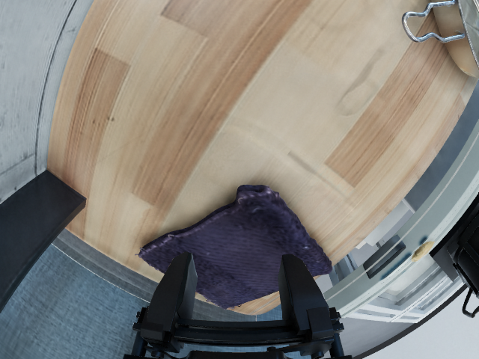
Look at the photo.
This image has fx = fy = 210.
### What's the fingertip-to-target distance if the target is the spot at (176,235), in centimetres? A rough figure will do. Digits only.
5

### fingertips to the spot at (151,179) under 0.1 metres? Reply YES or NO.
YES

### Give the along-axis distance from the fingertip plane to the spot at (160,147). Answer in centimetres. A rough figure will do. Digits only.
3

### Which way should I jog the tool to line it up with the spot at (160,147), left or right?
left

